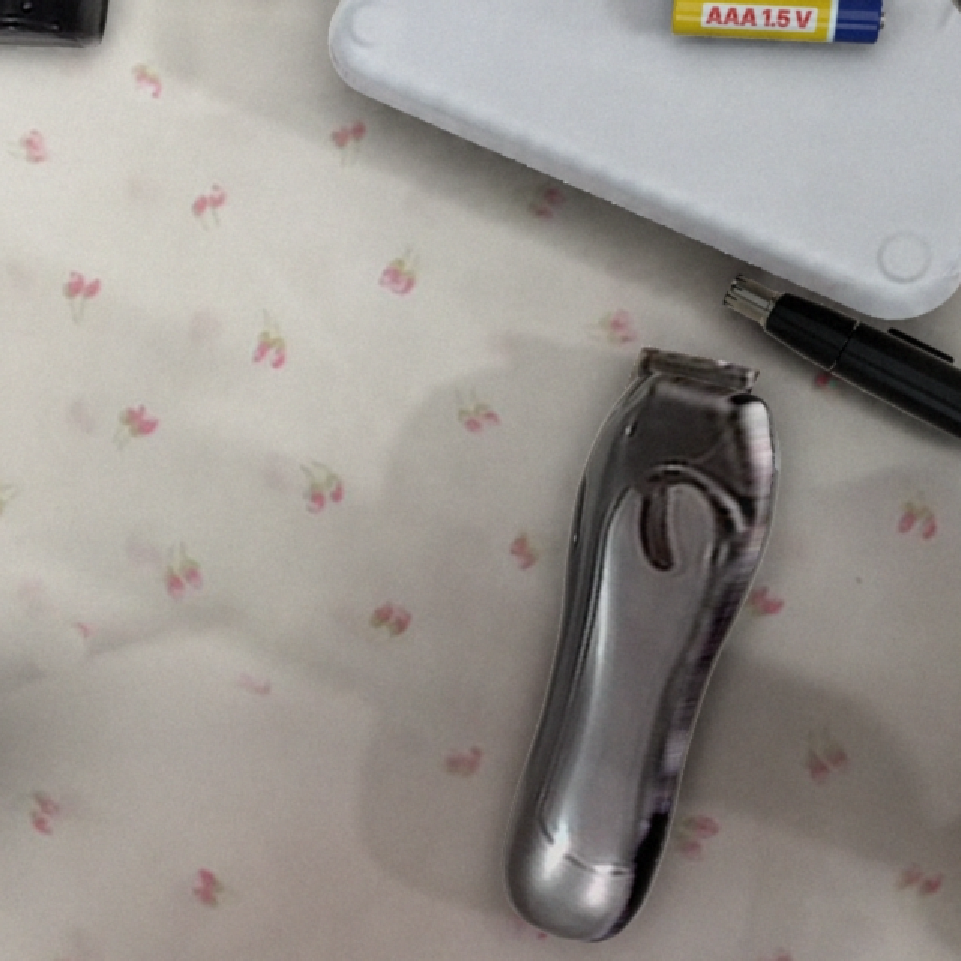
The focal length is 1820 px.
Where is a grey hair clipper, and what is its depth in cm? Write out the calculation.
Position in the image: (700, 463)
Opposite edges: (584, 942), (705, 357)
Size in pixels = sqrt((705 - 584)^2 + (942 - 357)^2) = 597 px
True size: about 13.2 cm
Distance from the camera = focal length * true size / size in pixels = 1820 * 13.2 / 597 = 40.2 cm
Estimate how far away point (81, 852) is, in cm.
44.6
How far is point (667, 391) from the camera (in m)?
0.403
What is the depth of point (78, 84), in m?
0.474
